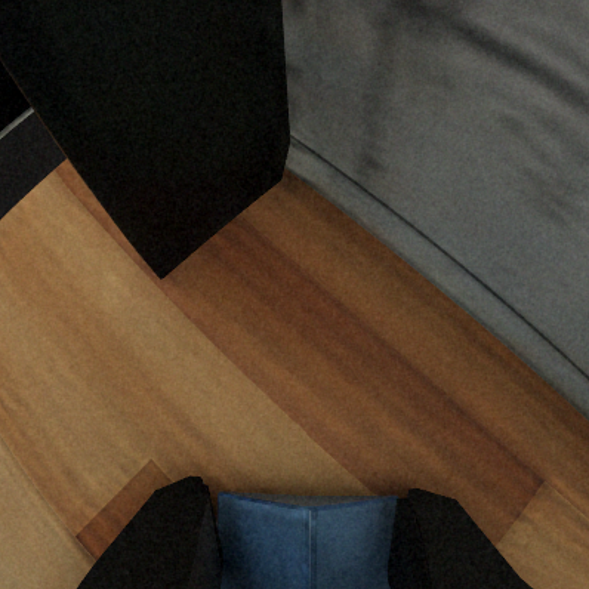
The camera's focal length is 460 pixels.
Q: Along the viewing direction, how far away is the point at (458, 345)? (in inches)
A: Approx. 4.1in
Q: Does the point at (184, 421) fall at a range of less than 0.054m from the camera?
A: No
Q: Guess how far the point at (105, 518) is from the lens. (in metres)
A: Approx. 0.092m
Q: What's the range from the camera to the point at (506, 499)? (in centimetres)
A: Approx. 9.0cm
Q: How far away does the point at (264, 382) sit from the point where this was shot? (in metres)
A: Approx. 0.102m
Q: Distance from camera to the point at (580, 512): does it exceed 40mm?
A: Yes
